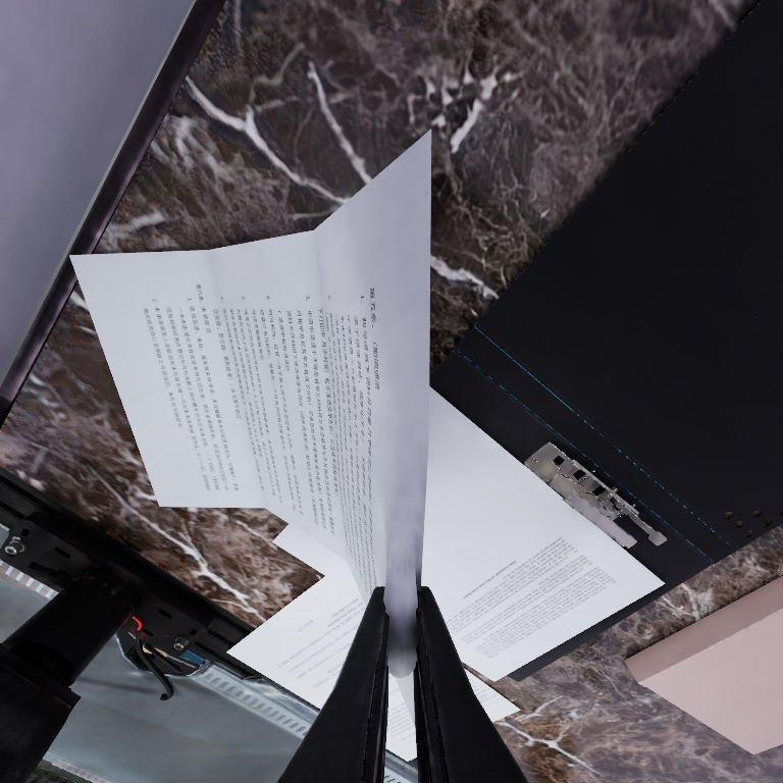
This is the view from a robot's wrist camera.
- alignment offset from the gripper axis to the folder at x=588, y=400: right 13.8 cm, up 1.8 cm
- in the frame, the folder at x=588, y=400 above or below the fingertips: above
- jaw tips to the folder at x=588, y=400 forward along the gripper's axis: 13.8 cm
